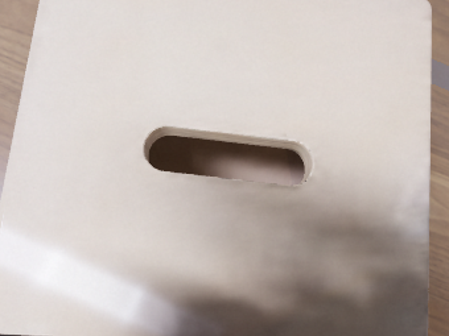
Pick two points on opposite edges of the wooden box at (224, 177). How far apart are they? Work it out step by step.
Physical span ≈ 14.8 cm
Endpoints: (10, 147), (428, 207)
Span in the image = √((428 − 10)² + (207 − 147)²) = 422 px
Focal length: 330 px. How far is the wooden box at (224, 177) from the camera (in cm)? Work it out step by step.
Distance = focal length × physical span / span in the image = 330 × 14.8 / 422 = 11.6 cm
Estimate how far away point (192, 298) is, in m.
0.109
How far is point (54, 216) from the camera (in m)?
0.110
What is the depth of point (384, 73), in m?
0.125
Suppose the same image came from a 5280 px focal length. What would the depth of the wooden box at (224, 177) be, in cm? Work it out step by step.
Distance = focal length × physical span / span in the image = 5280 × 14.8 / 422 = 185.2 cm
